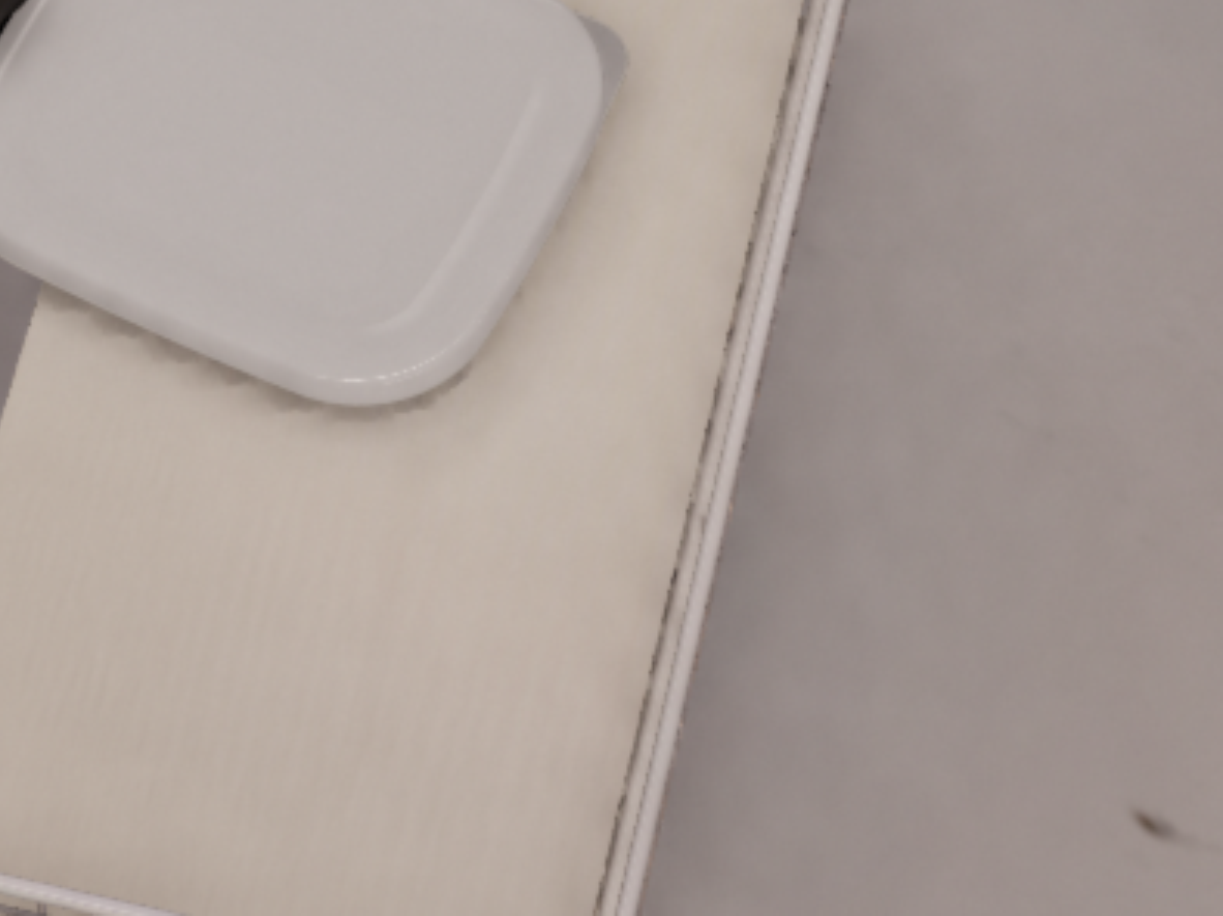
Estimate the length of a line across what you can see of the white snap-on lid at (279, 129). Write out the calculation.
Physical span: about 12.7 cm
Edge pixels: (16, 9), (540, 248)
Apparent span = sqrt((540 - 16)^2 + (248 - 9)^2) = 576 px
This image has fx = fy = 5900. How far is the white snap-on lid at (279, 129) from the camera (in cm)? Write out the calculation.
Depth = focal length * physical span / apparent span = 5900 * 12.7 / 576 = 130.1 cm
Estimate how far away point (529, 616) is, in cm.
122.5
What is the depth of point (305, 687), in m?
1.215
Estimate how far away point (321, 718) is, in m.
1.212
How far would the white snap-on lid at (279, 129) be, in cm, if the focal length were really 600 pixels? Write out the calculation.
Depth = focal length * physical span / apparent span = 600 * 12.7 / 576 = 13.2 cm
